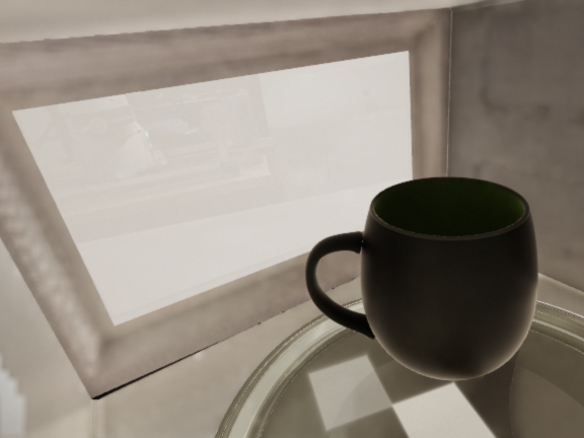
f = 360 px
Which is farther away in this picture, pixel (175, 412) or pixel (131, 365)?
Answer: That would be pixel (131, 365).
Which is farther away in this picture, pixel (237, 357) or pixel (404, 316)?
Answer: That would be pixel (237, 357).
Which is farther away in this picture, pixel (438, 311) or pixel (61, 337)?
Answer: That would be pixel (61, 337).
